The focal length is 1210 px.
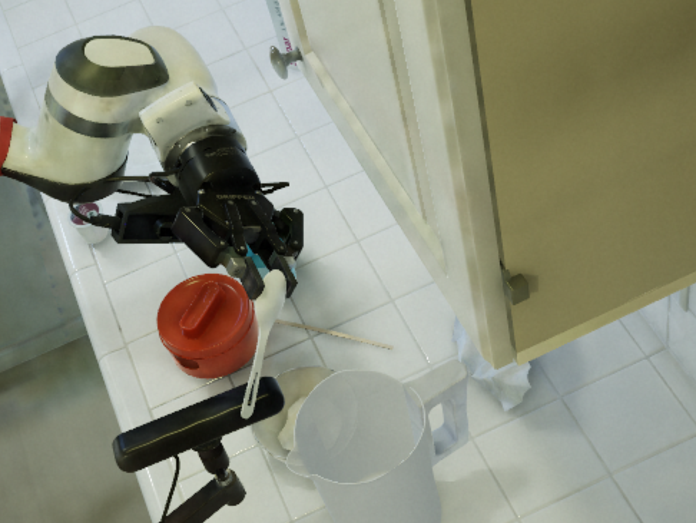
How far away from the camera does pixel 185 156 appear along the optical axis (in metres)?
1.18

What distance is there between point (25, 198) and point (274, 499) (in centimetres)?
117.1

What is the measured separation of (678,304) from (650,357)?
0.12 m

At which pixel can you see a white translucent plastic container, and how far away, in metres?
(348, 462), 1.326 metres

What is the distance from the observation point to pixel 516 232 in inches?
29.65

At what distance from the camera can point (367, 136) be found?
94.0cm

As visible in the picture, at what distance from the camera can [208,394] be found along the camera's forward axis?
4.853ft

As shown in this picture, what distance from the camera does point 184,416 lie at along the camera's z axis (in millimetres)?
1171

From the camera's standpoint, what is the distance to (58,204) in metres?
1.73

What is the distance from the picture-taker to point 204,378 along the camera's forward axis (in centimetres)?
149.5

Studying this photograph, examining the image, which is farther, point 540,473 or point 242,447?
point 242,447

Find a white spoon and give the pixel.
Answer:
(268,310)

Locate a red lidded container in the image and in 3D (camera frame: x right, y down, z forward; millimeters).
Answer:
[211, 334], at (-165, 88, 1464)

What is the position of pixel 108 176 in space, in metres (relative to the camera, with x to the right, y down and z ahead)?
(-0.258, -0.091, 1.301)

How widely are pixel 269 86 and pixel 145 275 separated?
37.1cm

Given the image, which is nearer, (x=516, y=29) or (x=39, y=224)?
(x=516, y=29)

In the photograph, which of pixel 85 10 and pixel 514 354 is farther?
pixel 85 10

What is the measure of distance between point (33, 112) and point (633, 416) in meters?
1.03

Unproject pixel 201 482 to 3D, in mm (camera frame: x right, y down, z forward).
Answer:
(-170, 256, 1404)

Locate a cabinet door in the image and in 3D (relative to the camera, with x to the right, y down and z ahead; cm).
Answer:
[383, 89], at (2.3, -11.1, 78.4)

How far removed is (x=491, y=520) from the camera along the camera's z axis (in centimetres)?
131.0
